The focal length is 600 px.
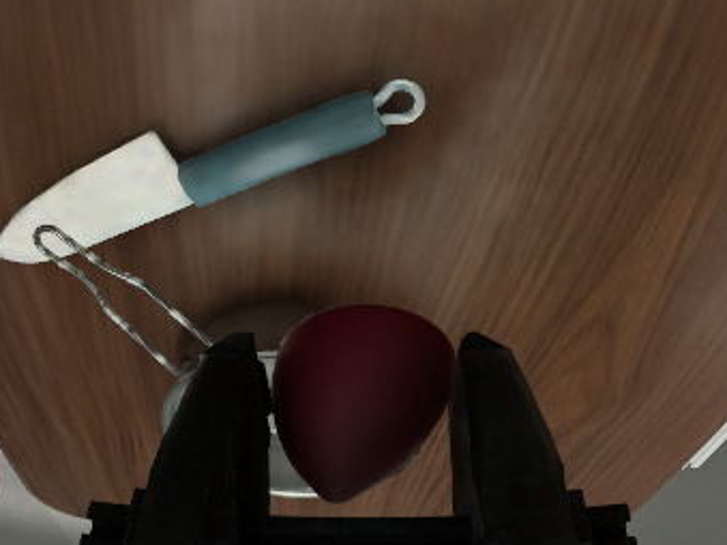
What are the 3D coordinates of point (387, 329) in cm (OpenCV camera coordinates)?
(0.5, 1.2, 12.1)

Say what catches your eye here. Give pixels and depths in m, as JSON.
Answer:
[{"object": "knife", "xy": [138, 164], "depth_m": 0.156}]

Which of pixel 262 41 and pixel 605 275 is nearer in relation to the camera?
pixel 262 41

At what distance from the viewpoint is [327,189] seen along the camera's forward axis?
0.564ft

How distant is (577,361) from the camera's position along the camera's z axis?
0.23 meters

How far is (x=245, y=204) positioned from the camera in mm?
174

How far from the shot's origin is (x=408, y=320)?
0.407 feet

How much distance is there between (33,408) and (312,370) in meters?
0.20

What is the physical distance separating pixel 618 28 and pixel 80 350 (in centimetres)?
21.9

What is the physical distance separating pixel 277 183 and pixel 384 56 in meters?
0.05

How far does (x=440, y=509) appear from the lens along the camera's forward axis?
1.045 feet

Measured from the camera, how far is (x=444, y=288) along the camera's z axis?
20.0 centimetres

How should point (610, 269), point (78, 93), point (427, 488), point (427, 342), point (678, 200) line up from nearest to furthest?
point (427, 342), point (78, 93), point (678, 200), point (610, 269), point (427, 488)

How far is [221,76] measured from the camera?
14.6cm

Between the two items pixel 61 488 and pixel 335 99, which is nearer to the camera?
pixel 335 99

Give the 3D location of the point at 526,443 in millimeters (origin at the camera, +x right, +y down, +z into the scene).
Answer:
(28, 30, 98)

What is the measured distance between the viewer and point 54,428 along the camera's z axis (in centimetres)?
25.8

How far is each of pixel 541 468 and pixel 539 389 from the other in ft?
0.51
